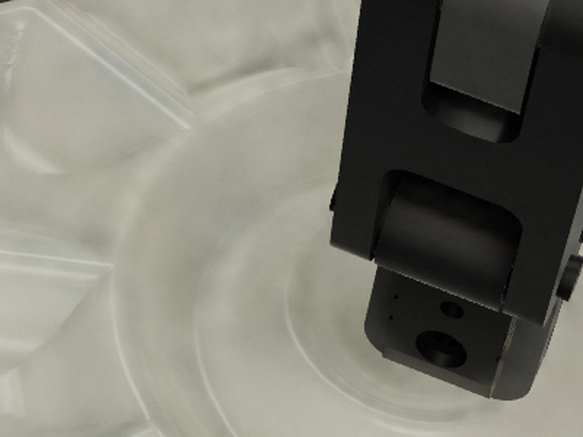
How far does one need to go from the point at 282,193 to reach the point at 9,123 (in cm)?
4.2

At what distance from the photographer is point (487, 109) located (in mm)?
258

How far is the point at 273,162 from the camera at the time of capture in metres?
0.400

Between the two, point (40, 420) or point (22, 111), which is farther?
point (22, 111)

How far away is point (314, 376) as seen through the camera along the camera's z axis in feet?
1.212

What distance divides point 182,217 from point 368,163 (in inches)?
4.83

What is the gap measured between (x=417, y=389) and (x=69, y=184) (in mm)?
60

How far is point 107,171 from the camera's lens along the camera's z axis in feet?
1.291

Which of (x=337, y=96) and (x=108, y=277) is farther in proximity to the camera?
(x=337, y=96)

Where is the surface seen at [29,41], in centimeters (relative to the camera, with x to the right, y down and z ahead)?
(-3.9, -2.6, 40.1)

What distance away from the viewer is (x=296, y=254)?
38.1 cm

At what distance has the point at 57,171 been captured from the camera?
1.300 ft

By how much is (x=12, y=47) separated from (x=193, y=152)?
0.033 m

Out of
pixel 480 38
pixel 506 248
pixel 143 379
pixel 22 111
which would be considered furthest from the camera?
pixel 22 111

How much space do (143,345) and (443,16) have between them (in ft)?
0.452

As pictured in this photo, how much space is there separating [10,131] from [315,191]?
0.046m

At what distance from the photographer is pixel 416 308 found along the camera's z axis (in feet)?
1.040

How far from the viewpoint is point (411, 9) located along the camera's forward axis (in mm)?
243

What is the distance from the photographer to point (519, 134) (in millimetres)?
254

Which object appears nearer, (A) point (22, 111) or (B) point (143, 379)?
(B) point (143, 379)

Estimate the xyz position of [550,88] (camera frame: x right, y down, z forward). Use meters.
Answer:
(0.023, -0.012, 0.245)

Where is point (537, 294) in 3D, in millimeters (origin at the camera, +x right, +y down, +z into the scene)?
(25, 8, 277)

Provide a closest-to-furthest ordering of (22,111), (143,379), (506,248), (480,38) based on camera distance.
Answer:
(480,38) < (506,248) < (143,379) < (22,111)
